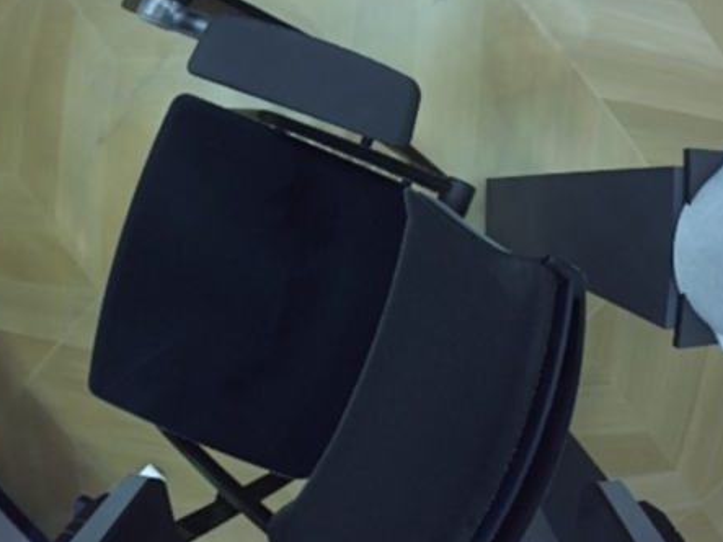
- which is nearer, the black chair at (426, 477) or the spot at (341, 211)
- The black chair at (426, 477).
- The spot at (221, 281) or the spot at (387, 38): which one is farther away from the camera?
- The spot at (387, 38).
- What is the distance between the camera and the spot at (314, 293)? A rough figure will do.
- 0.64 m.
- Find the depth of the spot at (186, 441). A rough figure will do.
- 0.68 m.
